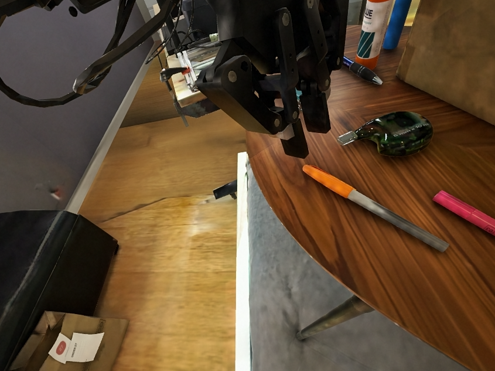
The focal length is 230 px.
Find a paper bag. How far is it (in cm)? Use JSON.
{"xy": [50, 357], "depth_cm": 78.7}
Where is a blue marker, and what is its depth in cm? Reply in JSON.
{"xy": [400, 9], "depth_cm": 28.3}
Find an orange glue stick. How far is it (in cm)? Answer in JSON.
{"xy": [375, 33], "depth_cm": 27.1}
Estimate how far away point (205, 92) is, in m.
0.139
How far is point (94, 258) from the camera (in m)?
1.178
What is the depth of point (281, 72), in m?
0.146
